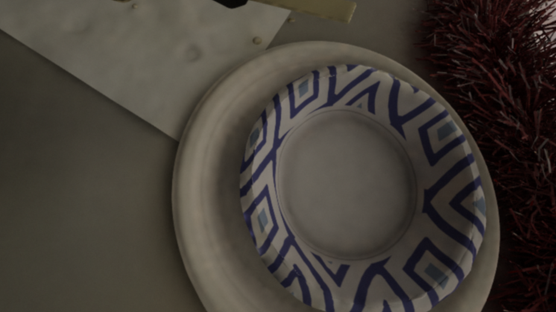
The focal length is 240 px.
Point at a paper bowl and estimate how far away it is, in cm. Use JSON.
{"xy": [408, 202], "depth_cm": 17.6}
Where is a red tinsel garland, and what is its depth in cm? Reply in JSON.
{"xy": [529, 177], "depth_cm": 17.0}
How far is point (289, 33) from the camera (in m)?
0.224
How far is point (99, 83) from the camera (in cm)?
19.1
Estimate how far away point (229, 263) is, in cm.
15.1
